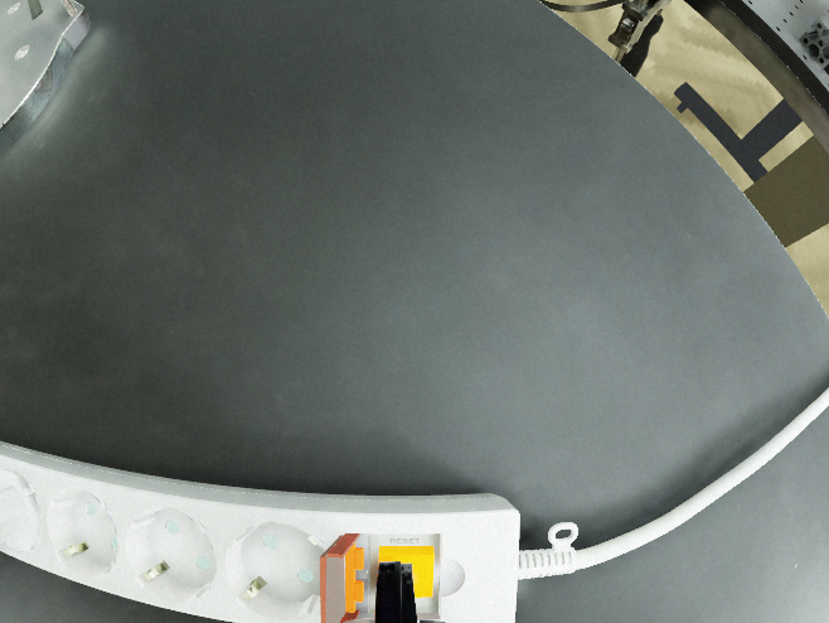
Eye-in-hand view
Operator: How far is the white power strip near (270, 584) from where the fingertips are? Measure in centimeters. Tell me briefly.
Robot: Something like 5.3 centimetres.
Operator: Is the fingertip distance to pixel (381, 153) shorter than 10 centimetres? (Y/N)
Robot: N.
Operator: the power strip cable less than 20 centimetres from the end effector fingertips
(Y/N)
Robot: Y.
